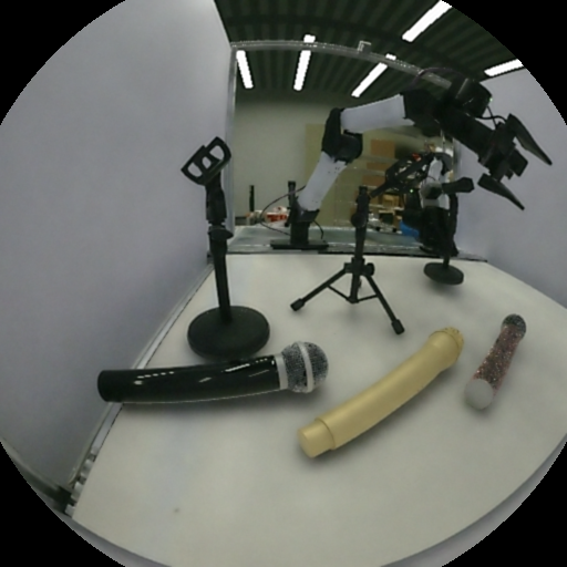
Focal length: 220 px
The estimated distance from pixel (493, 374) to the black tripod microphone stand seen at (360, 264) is two hundred forty-four millimetres.
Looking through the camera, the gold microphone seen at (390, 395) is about one hundred fifty-eight millimetres away.
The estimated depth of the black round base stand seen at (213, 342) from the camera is two hundred fifty-one millimetres.
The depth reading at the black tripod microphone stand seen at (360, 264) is three hundred twenty-nine millimetres.
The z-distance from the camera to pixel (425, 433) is one hundred forty-four millimetres.
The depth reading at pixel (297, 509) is ninety-seven millimetres.
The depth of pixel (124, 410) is one hundred sixty millimetres.
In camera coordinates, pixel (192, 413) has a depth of one hundred seventy-five millimetres.
